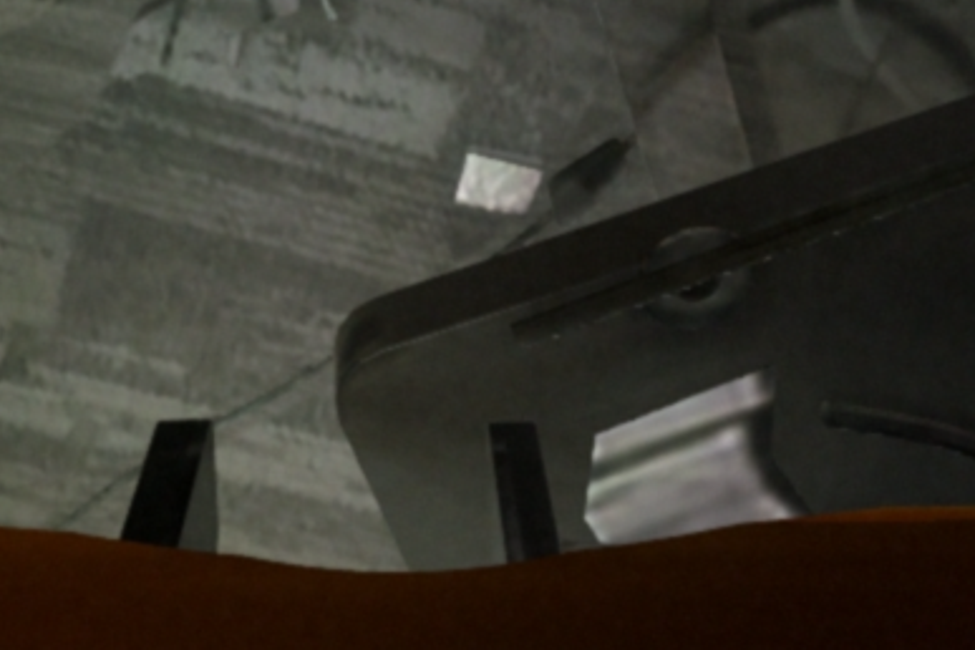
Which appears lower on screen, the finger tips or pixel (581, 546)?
pixel (581, 546)
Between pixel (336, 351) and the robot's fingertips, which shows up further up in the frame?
pixel (336, 351)
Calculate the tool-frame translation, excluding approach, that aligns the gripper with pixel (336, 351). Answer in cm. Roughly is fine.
left 1 centimeter; down 3 centimeters
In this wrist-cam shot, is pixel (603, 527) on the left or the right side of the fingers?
right
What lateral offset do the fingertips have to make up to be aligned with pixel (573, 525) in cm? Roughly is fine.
right 4 centimeters
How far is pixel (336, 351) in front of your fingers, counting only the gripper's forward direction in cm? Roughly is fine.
10 centimeters
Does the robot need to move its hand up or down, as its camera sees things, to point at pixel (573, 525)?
down
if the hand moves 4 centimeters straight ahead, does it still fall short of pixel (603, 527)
yes
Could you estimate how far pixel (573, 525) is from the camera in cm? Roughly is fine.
31 centimeters
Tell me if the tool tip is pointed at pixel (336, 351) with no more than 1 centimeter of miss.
no
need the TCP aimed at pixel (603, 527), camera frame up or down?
down
